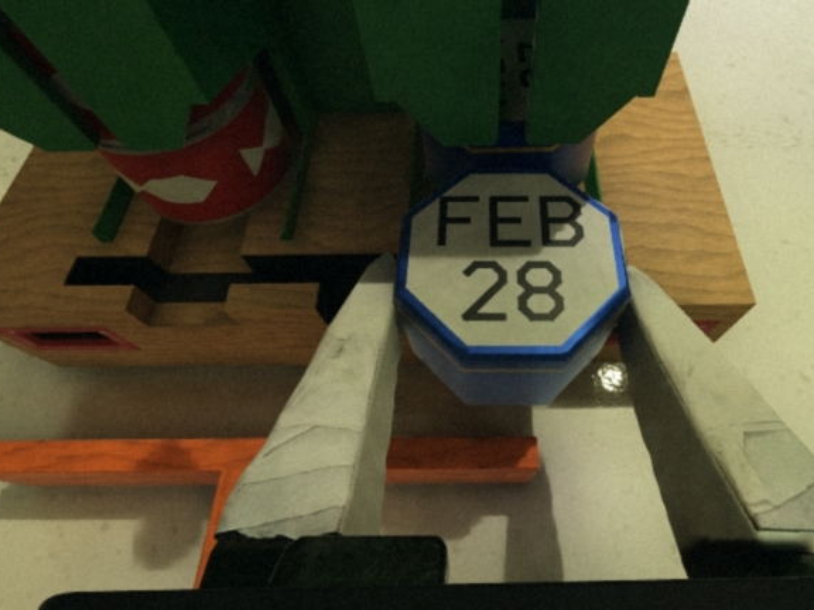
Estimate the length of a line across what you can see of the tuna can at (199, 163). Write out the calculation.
Physical span ≈ 5.0 cm
Edge pixels: (139, 196), (280, 120)
Apparent span = √((280 - 139)² + (196 - 120)²) = 160 px
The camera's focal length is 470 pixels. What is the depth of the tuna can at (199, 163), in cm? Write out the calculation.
Distance = focal length × physical span / apparent span = 470 × 5.0 / 160 = 14.7 cm
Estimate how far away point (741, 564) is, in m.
0.065
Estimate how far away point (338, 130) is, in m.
0.183
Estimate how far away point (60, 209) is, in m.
0.166
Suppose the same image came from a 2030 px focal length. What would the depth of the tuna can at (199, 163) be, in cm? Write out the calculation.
Distance = focal length × physical span / apparent span = 2030 × 5.0 / 160 = 63.4 cm
